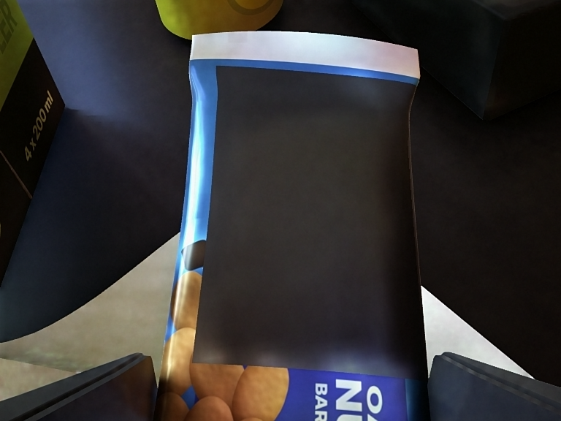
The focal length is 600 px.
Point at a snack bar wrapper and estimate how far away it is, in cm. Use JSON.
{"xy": [291, 330], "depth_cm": 9.9}
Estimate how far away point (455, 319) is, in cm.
17.2
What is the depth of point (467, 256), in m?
0.186
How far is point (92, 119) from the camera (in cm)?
24.4
